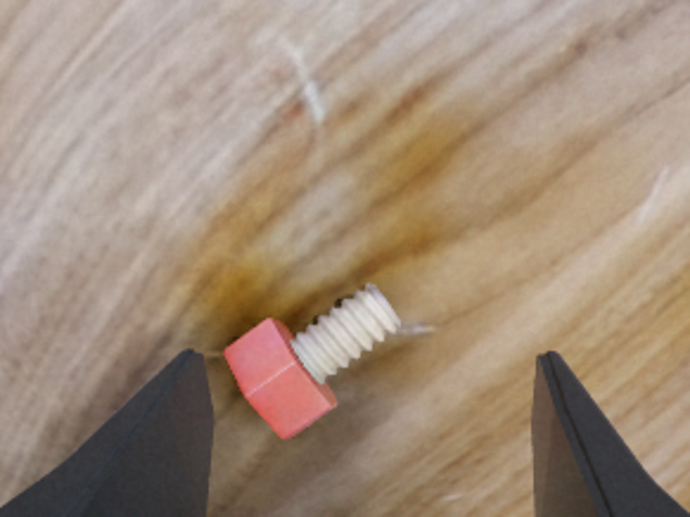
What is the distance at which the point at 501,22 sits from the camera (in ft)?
0.381

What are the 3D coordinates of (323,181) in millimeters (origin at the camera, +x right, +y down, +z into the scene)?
(-4, -16, 128)

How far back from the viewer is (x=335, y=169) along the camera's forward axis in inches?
5.01

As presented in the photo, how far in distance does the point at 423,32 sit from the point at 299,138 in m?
0.032

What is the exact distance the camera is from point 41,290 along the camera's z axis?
136 mm

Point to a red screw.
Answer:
(299,392)

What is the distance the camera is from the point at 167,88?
0.396ft

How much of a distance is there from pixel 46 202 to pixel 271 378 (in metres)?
0.063

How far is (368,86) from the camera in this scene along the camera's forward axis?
0.121 m

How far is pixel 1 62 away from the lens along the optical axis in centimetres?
11.8

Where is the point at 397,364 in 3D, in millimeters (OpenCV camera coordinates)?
(12, 24, 144)

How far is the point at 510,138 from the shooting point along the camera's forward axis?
125mm

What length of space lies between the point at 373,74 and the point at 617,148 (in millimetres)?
54

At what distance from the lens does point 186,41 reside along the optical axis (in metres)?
0.117
